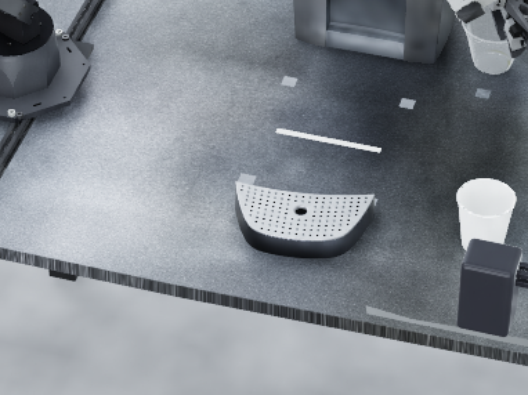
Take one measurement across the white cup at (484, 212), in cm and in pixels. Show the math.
Real span: about 7.0 cm
Opposite edges: (459, 215), (512, 209)
Span in the image = sqrt((512 - 459)^2 + (215 - 209)^2) = 53 px
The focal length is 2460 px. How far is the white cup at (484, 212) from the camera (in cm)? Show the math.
Depth = focal length * real span / span in the image = 2460 * 7.0 / 53 = 324.9 cm
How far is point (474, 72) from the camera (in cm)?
350.7
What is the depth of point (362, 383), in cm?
408.4
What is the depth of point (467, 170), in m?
3.349
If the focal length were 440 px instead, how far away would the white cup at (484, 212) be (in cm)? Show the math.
Depth = focal length * real span / span in the image = 440 * 7.0 / 53 = 58.1 cm
